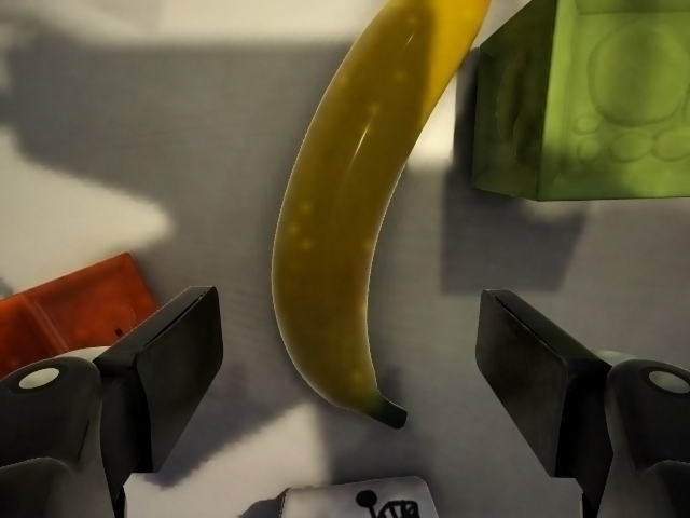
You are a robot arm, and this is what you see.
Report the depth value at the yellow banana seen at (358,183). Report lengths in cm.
Approx. 11.2 cm
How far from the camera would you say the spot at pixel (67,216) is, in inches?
Approx. 6.0 in
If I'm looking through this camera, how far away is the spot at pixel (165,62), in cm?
Approx. 13.7 cm
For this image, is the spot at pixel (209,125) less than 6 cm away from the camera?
No
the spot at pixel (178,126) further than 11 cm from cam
Yes
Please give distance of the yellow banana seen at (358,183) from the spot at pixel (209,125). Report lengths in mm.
Approx. 73 mm
